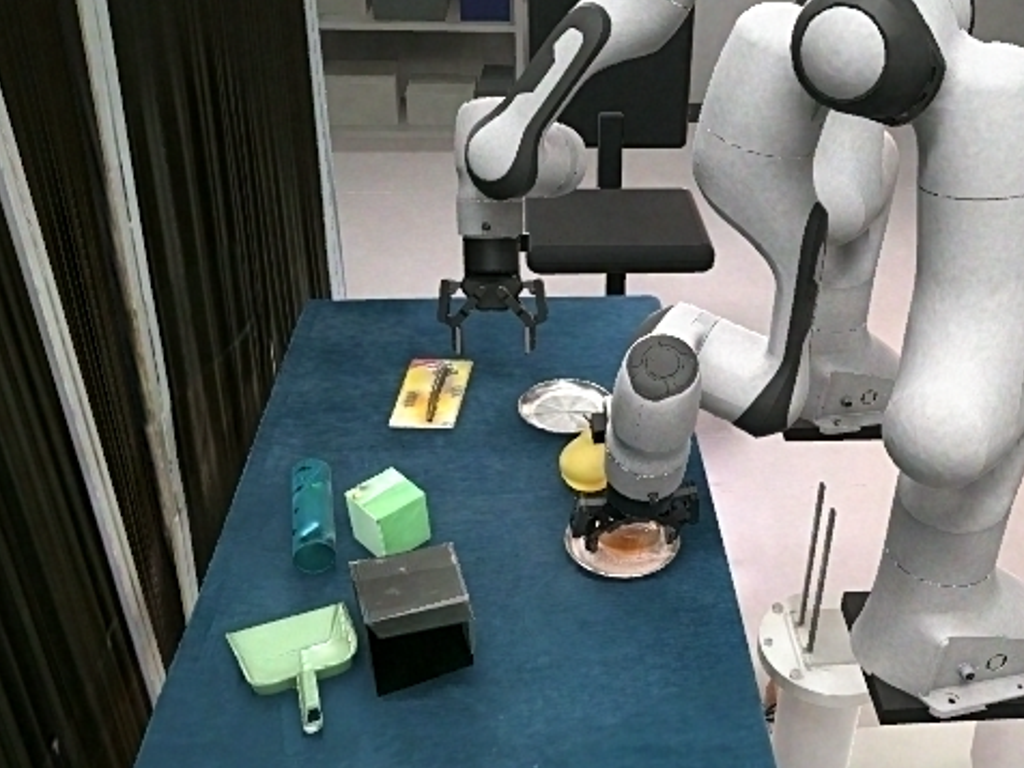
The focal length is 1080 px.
### Tell me how far it is between the yellow carded package at column 427, row 403 and the light green cube block at column 401, row 515. Report lengths in m. No need to be exact.
0.3 metres.

### Which is the far one, the black box at column 405, row 601 or the teal cylinder at column 308, row 521?
[a] the black box
[b] the teal cylinder
b

### Estimate the camera's range to the light green dustpan at column 323, row 635.
[a] 0.3 metres
[b] 0.2 metres
[c] 1.2 metres
[d] 0.6 metres
c

### Grasp planning: width of the black box at column 405, row 601 in m? No need to be exact.
0.1 metres.

### Give the depth of the light green cube block at column 401, row 515 relative to the camera.
[a] 1.2 metres
[b] 0.6 metres
a

